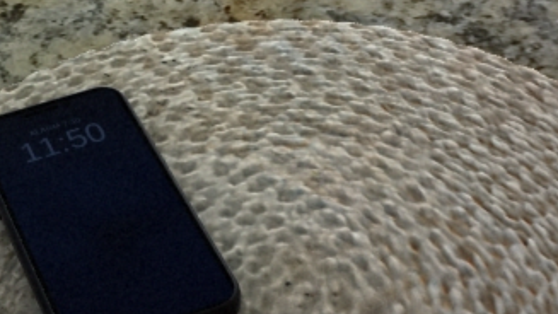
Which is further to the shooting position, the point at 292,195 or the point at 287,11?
the point at 287,11

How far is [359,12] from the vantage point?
638mm

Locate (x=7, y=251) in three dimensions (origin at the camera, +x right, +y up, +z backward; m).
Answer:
(-0.112, -0.039, -0.507)

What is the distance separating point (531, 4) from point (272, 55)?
14.1 centimetres

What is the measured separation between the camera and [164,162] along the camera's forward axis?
20.84 inches

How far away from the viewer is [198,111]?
1.882ft

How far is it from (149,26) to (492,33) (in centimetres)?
17.1

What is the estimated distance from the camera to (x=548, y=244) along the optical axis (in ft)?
1.704

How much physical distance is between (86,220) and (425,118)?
0.548ft

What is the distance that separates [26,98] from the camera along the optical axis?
577 millimetres

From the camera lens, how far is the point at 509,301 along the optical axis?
0.497m

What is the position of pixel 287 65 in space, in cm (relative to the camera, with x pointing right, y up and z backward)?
(0.4, 4.4, -59.9)

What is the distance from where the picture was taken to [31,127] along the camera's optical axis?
544mm

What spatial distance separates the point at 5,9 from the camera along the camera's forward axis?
63.4cm

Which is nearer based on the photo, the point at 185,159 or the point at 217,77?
the point at 185,159

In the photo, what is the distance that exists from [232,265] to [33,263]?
81 millimetres

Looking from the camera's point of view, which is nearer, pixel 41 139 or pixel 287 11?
pixel 41 139

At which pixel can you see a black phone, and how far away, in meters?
(46, 162), 0.528 meters
